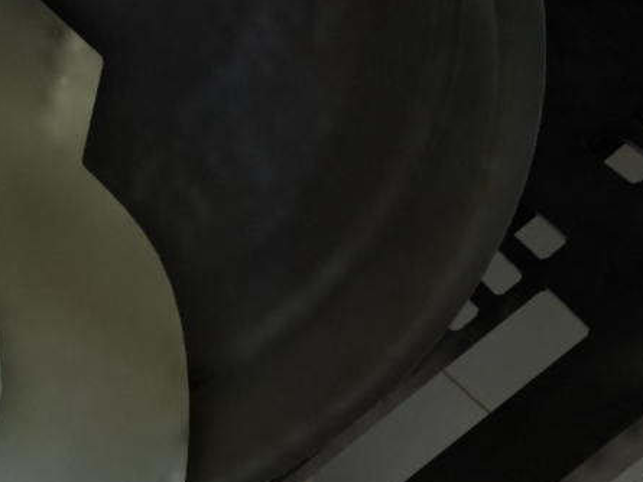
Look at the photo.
pixel (291,481)-pixel (439,388) closer to camera: pixel (291,481)
depth at pixel (162,246): 42.8 cm
pixel (320,335) depth: 39.1 cm
